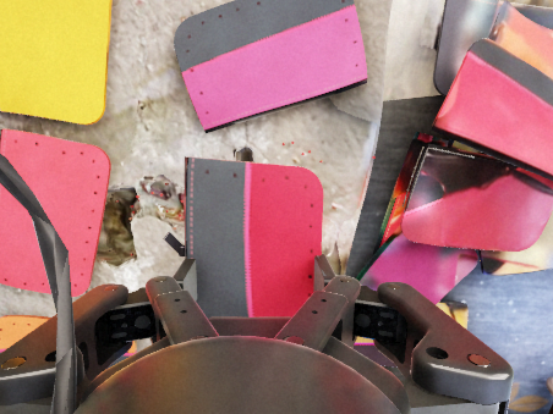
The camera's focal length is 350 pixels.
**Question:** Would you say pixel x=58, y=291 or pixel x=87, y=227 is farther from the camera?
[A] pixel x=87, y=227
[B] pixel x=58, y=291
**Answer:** A

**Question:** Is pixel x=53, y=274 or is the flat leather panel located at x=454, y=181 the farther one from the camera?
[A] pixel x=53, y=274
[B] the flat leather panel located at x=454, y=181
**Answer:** B

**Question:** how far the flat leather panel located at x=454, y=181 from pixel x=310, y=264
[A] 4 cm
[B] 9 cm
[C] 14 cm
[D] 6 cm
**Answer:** C

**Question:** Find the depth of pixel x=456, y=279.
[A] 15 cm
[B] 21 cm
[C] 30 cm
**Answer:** C

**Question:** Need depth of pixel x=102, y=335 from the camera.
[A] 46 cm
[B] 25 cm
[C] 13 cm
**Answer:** C

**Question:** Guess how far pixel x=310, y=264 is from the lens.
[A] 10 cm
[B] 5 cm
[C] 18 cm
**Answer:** C

